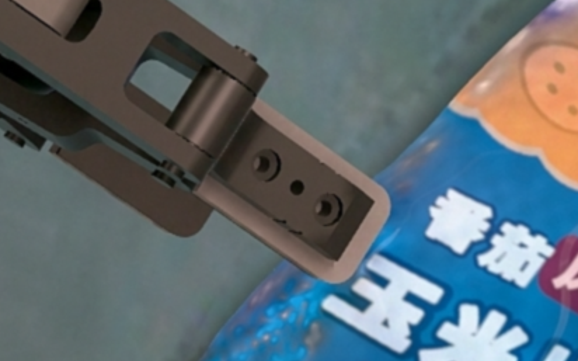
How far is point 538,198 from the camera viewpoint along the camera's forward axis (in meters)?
0.774

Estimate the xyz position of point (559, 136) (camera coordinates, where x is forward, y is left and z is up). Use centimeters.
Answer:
(78.1, -6.3, 1.0)

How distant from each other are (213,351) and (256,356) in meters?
0.014

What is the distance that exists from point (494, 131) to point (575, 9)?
41mm

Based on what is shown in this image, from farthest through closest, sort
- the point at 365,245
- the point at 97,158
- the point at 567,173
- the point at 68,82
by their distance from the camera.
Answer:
the point at 567,173, the point at 97,158, the point at 365,245, the point at 68,82

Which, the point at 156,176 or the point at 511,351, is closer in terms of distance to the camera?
the point at 156,176

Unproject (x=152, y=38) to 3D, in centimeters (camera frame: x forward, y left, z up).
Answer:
(64.6, 2.6, 2.7)

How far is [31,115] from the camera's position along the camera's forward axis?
64.5 cm

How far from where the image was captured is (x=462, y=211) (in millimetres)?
776

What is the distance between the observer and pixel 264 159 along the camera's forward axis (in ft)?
2.139

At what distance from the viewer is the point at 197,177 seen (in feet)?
2.045

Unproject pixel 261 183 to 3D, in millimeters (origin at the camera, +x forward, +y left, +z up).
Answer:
(647, 5, -1)

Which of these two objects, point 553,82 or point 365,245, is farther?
point 553,82

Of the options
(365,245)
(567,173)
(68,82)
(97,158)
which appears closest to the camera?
(68,82)

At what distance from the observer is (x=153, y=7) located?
61.7cm

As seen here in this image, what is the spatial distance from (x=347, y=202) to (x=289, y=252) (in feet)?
0.050

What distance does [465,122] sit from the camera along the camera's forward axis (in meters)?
0.793

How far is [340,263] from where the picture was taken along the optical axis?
663 mm

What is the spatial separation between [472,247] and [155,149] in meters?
0.167

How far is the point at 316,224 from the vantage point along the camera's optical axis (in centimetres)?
65.3

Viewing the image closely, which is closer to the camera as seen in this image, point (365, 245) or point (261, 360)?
point (365, 245)

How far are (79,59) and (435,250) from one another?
7.06 inches

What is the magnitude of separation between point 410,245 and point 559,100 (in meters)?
0.051
